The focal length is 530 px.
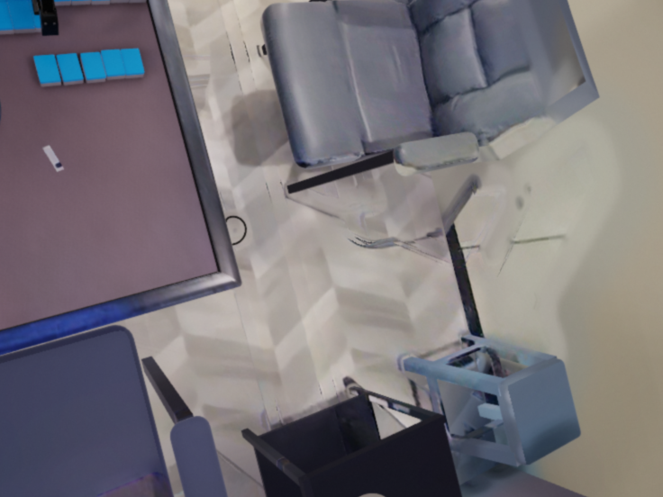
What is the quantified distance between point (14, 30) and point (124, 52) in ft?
0.638

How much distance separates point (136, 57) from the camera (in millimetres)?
1062

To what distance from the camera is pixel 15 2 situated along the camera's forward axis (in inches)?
38.37

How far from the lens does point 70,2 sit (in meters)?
1.033

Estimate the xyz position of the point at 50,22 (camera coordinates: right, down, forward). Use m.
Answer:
(-0.496, -0.397, 0.912)

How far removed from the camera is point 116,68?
104.4 cm

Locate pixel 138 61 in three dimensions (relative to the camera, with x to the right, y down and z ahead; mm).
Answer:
(-399, -383, 1063)

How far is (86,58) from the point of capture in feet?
3.349

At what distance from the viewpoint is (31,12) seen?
98.5 centimetres

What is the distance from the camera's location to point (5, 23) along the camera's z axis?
3.165 ft

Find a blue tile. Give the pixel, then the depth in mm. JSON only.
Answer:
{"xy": [22, 18], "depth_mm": 978}

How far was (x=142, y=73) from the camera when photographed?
106.9 centimetres
